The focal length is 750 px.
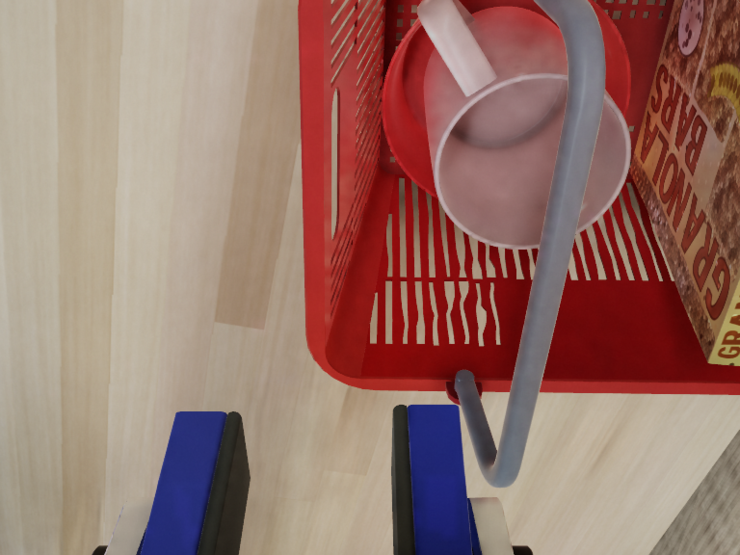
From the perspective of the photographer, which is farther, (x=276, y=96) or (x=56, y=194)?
(x=56, y=194)

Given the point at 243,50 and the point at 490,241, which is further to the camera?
the point at 243,50

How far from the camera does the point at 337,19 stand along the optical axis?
269 mm

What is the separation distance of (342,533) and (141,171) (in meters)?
0.356

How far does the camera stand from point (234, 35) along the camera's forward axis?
15.24 inches

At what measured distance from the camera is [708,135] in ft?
1.054

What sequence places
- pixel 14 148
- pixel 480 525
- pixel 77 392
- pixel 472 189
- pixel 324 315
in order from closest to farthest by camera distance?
pixel 480 525 < pixel 324 315 < pixel 472 189 < pixel 14 148 < pixel 77 392

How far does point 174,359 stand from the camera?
0.517m

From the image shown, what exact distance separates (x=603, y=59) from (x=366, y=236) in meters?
0.219

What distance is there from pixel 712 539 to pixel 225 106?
536 mm

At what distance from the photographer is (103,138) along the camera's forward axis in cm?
42.0

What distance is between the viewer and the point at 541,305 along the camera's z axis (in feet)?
0.725

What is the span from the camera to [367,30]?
0.334 m

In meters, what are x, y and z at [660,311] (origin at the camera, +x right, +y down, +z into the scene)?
(0.142, 0.017, 0.370)

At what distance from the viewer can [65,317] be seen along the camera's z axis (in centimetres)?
49.4

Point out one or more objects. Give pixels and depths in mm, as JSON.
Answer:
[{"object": "red basket", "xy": [585, 329], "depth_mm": 361}]

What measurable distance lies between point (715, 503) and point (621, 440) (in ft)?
0.476

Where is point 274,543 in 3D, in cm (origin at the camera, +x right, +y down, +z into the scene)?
(-8.1, 22.6, 63.9)
